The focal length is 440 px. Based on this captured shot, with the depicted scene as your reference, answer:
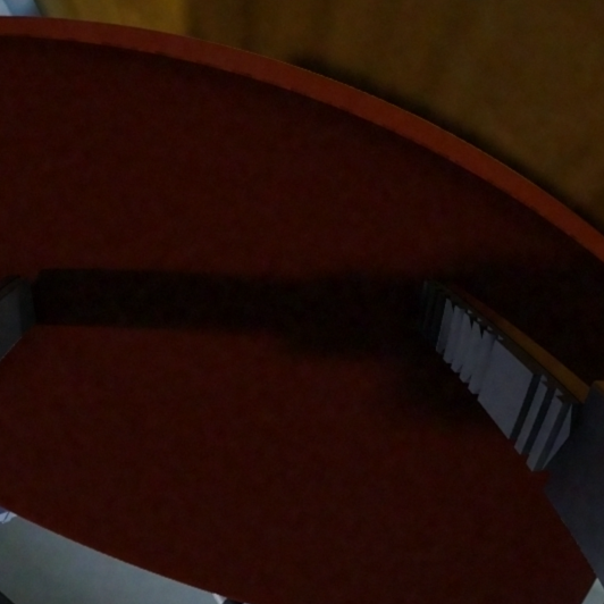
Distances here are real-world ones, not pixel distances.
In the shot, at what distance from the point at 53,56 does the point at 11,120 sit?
0.02 metres

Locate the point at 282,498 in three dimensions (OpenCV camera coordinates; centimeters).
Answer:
(-0.4, 4.7, 9.7)

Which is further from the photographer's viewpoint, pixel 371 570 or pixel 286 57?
pixel 286 57

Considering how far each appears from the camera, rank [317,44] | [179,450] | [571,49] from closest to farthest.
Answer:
[179,450], [571,49], [317,44]

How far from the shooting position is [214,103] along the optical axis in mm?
106

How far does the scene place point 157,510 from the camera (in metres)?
0.09

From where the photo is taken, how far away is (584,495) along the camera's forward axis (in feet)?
0.16

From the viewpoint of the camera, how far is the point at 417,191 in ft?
0.37

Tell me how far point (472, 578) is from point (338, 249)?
3.92 inches

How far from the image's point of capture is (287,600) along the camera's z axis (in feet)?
0.31

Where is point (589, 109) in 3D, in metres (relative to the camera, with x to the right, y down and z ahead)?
(0.123, -0.085, 0.149)

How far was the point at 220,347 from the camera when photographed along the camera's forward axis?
0.10 meters

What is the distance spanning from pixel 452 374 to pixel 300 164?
0.06m

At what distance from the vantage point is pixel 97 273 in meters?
0.10

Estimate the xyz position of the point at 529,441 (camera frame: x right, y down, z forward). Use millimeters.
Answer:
(36, 19, 60)

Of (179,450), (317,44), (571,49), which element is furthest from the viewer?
(317,44)

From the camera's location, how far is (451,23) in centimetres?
15.7

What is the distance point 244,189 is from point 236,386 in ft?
0.15

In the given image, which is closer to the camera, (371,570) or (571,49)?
(371,570)

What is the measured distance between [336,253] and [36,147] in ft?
0.27

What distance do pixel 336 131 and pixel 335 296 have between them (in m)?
0.04

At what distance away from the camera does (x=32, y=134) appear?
9.7 cm
